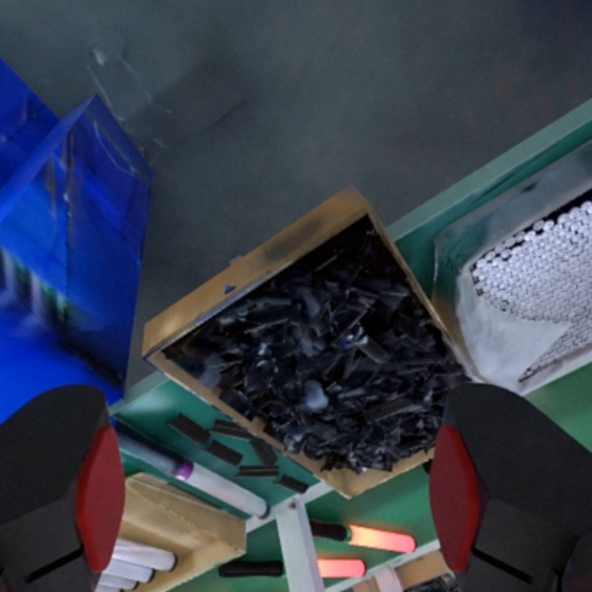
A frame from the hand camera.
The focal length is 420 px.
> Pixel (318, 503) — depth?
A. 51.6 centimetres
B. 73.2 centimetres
B
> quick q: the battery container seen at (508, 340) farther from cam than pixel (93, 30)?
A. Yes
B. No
B
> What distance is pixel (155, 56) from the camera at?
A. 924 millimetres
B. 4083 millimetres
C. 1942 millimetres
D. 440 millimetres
A
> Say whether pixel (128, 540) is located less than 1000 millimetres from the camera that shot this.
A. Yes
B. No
A
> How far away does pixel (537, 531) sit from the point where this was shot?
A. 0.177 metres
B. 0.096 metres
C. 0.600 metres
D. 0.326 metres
B
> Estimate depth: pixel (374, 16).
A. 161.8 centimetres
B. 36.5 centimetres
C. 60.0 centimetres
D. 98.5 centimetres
D
